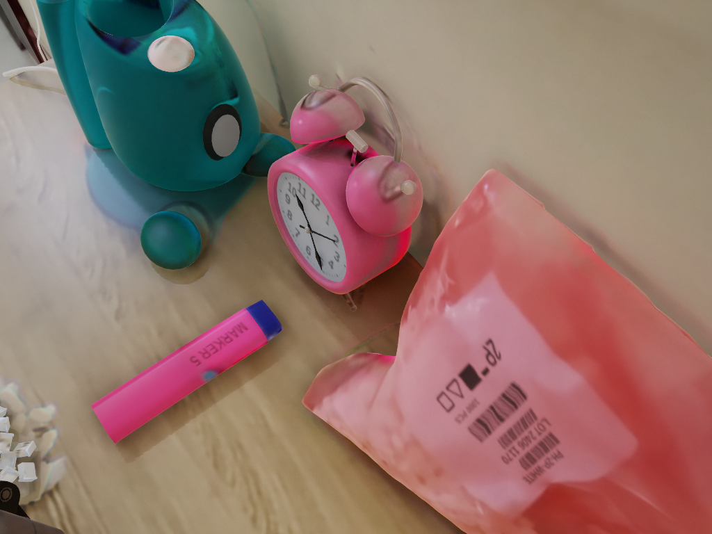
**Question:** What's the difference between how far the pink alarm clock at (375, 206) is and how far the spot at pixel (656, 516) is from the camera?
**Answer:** 0.07 meters

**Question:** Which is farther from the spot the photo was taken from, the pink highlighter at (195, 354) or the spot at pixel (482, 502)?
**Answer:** the pink highlighter at (195, 354)

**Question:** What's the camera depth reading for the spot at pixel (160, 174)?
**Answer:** 0.44 meters

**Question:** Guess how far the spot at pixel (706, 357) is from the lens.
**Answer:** 0.24 meters

